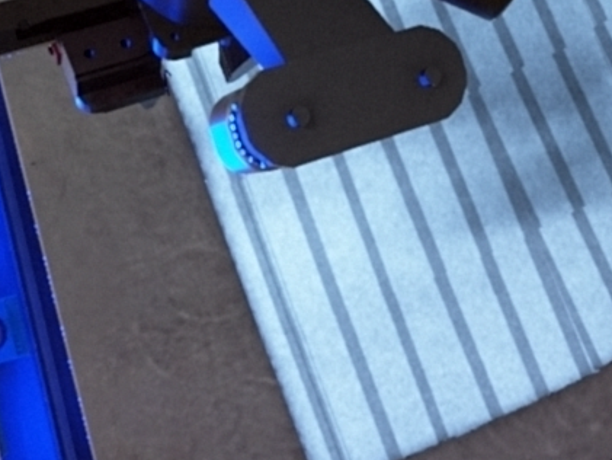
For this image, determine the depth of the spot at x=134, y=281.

512 millimetres

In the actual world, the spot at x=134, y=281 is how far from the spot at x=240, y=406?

80 millimetres

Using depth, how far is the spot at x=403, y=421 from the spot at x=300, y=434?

52 millimetres

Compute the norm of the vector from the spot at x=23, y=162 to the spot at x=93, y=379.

110 millimetres

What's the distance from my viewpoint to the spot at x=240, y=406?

515 millimetres

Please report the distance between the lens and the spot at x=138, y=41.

340 millimetres

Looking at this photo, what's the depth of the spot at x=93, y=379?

509 millimetres

